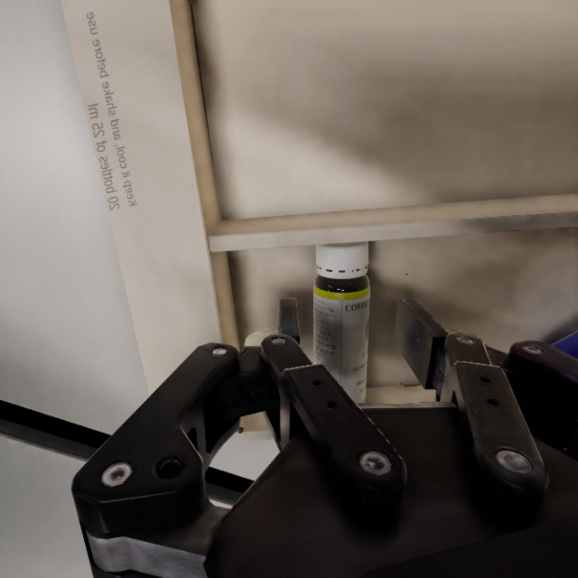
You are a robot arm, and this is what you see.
**Compare the spot at pixel 244,367 with the spot at pixel 480,319: which one is closer to the camera?
A: the spot at pixel 480,319
B: the spot at pixel 244,367**
B

**Compare the spot at pixel 153,31 with the spot at pixel 440,537: which one is closer to the camera?
A: the spot at pixel 153,31
B: the spot at pixel 440,537**
B

**Compare the spot at pixel 471,368 with the spot at pixel 413,377: which one is closer to the camera?
A: the spot at pixel 471,368
B: the spot at pixel 413,377**
A

**How much distance separates the camera from the spot at pixel 264,324?
A: 182 millimetres
B: 331 millimetres**
A

**If you stretched a string from the spot at pixel 471,368 straight to the spot at pixel 413,377, how long would it be?
A: 98 millimetres
B: 52 millimetres
C: 28 millimetres
D: 183 millimetres**
A

